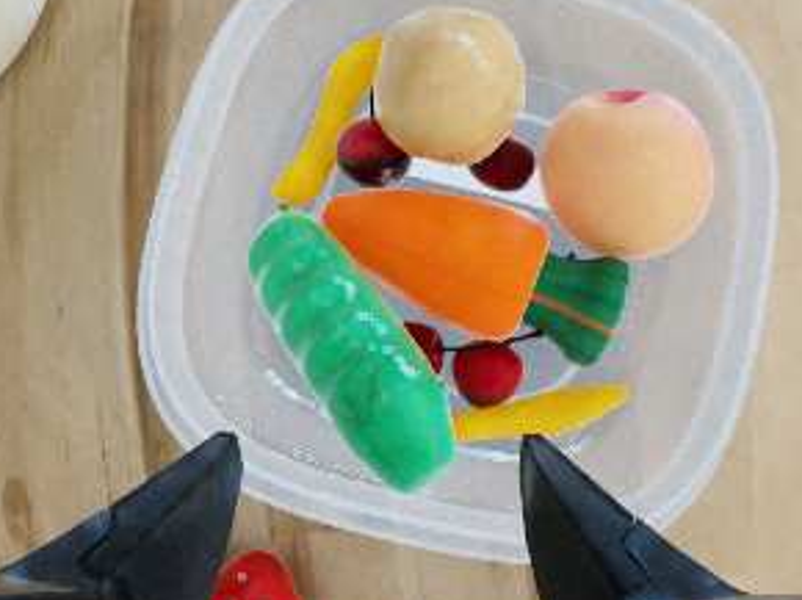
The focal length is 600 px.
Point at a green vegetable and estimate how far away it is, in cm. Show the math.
Pixel: (341, 316)
Endpoints: (305, 381), (398, 315)
Span in pixels = sqrt((398 - 305)^2 + (381 - 315)^2) = 114 px
Physical span ≈ 2.9 cm
Distance from the camera = focal length * physical span / span in pixels = 600 * 2.9 / 114 = 15.3 cm
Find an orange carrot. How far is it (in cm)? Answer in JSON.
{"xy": [490, 277], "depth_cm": 15.7}
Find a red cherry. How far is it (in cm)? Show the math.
Pixel: (471, 385)
Endpoints: (453, 382), (525, 373)
Span in pixels = sqrt((525 - 453)^2 + (382 - 373)^2) = 73 px
Physical span ≈ 2.2 cm
Distance from the camera = focal length * physical span / span in pixels = 600 * 2.2 / 73 = 18.1 cm
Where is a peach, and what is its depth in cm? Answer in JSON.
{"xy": [648, 178], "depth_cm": 14.5}
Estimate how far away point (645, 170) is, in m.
0.144
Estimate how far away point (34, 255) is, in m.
0.200
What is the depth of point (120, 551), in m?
0.072
